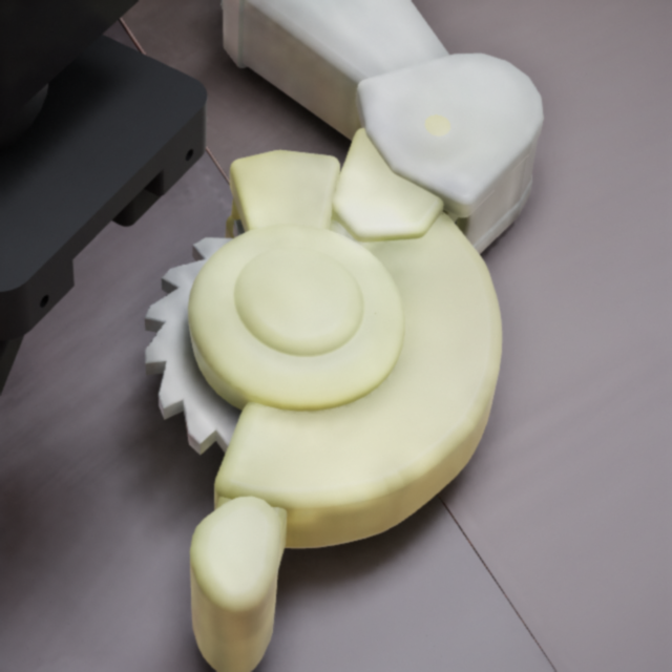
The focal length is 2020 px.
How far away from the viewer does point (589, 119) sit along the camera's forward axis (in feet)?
1.694

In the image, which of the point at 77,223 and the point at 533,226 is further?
the point at 533,226

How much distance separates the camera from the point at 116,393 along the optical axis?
0.487 m

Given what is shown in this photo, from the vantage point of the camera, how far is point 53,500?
1.561ft

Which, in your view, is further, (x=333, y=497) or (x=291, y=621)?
(x=291, y=621)

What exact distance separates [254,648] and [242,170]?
0.112 m

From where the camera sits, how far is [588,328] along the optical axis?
491 millimetres

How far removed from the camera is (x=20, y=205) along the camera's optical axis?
1.177 feet

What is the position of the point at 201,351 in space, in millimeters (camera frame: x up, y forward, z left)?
(-3, 444, 30)

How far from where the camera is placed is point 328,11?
49.5 centimetres

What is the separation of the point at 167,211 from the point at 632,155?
0.118 metres

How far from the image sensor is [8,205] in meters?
0.358

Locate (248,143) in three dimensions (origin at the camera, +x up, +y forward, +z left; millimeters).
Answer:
(49, 516, 22)

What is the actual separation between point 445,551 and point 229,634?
0.068m

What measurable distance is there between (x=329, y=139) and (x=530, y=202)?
0.177 ft

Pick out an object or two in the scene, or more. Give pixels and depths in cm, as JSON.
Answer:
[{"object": "yellow toy saw", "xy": [362, 428], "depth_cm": 43.9}]

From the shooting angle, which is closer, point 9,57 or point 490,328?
point 9,57

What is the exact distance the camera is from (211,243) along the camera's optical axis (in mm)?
474
